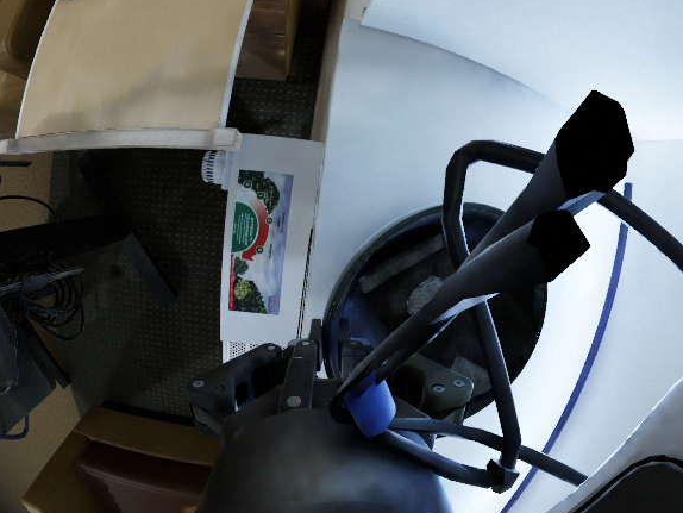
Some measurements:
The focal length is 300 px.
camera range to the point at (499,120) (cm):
25.9
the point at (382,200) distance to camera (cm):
25.4
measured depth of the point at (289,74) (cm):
90.9
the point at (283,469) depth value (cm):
5.3
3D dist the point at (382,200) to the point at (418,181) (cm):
3.7
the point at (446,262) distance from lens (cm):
23.5
